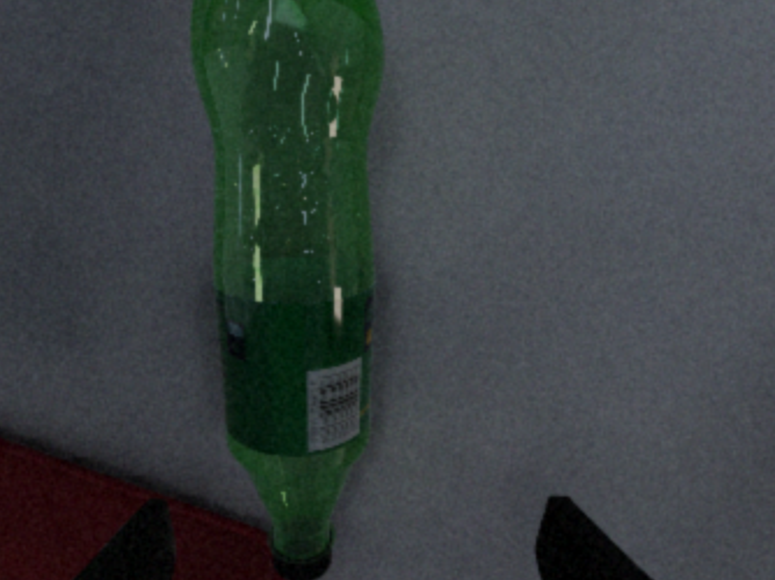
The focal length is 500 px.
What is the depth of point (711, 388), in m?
0.221
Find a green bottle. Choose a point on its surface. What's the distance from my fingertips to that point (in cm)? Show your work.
Where the fingertips would meet: pixel (356, 530), depth ≈ 13.8 cm
Green bottle: pixel (293, 126), depth ≈ 14.8 cm
Forward = object depth - fingertip depth = 14.8 - 13.8 = 1.0 cm
Right of the fingertips ≈ -1.8 cm
Down from the fingertips ≈ -11.5 cm
Straight-line distance = √(forward² + right² + down²) = √(1.0² + (-1.8)² + (-11.5)²) = 11.7 cm
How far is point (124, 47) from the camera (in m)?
0.202
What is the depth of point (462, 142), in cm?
19.8
